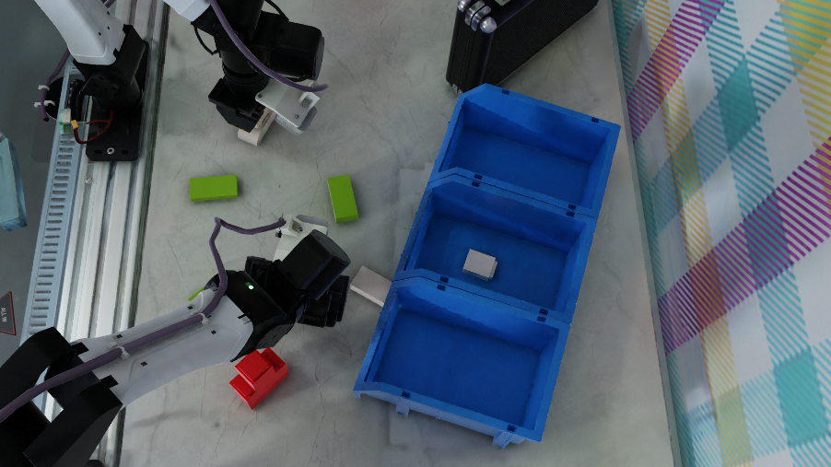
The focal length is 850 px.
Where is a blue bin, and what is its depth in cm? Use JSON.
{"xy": [463, 343], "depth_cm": 115.8}
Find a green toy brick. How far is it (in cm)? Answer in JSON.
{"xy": [338, 196], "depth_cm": 120.3}
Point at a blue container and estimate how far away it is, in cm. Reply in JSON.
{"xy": [470, 214], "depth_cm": 120.6}
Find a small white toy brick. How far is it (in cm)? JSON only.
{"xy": [487, 265], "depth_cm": 119.2}
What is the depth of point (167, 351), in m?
0.754
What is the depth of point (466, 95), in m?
1.233
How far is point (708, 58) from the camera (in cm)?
109.7
